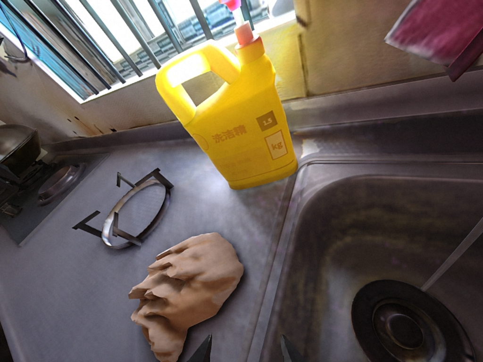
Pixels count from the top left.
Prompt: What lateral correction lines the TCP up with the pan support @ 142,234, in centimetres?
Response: 20.9 cm left

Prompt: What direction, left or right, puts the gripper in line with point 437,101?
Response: Right

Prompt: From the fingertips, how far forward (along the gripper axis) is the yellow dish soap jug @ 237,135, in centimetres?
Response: 13.0 cm

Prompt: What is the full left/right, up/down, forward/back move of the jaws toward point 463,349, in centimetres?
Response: 30.1 cm right; 11.5 cm down; 15.3 cm forward

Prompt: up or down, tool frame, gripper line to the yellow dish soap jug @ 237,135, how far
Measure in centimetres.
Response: 18.1 cm up

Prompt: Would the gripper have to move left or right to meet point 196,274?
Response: Left

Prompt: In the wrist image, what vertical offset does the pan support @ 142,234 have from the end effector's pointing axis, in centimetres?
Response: 1.7 cm up

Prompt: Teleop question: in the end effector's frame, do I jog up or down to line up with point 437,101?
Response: Up

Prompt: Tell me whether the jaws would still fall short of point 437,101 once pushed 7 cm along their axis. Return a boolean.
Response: True

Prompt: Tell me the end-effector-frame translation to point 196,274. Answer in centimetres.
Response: 6.1 cm left; 1.0 cm down; 12.8 cm forward

